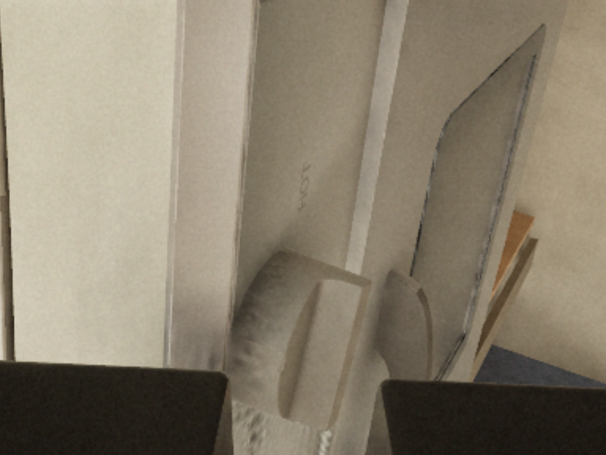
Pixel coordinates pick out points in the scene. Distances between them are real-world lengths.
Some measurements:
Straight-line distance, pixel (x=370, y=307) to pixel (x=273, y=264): 9 cm.
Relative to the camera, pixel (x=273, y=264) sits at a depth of 20 cm.
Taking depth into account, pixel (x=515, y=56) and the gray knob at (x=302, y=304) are 24 cm apart.
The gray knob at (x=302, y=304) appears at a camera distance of 20 cm.
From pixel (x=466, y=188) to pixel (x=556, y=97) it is 42 cm.
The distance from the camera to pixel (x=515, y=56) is 40 cm.
